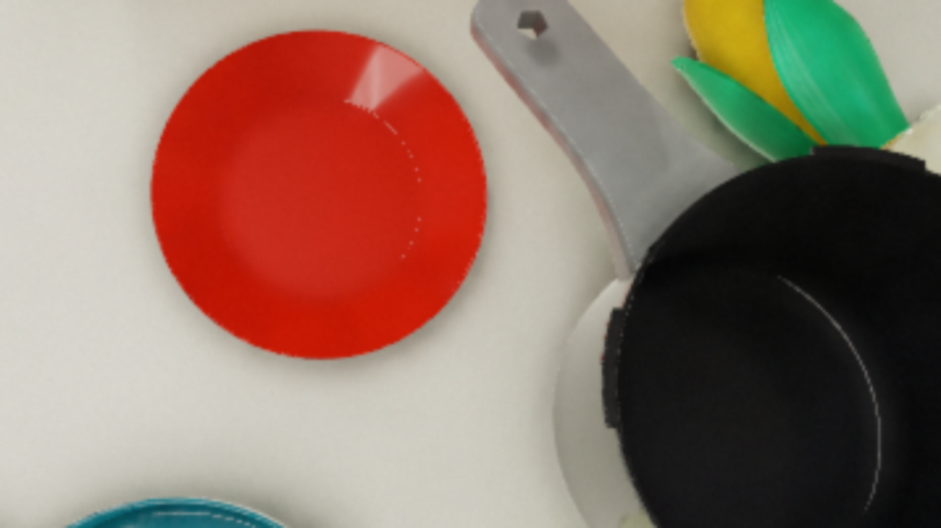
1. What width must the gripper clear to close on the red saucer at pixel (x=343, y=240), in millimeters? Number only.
99
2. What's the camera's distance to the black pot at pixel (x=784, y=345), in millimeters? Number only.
304
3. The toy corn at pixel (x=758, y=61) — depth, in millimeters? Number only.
283
